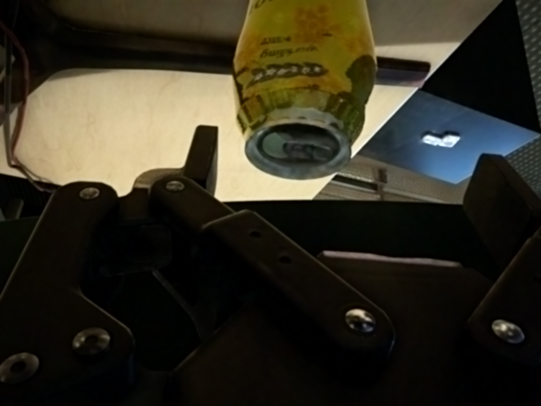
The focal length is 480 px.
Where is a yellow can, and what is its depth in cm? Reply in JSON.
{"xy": [294, 125], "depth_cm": 22.7}
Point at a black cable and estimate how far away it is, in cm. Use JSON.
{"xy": [8, 50], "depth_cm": 33.0}
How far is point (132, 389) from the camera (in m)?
0.077
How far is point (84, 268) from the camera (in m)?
0.089
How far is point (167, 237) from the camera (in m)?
0.115
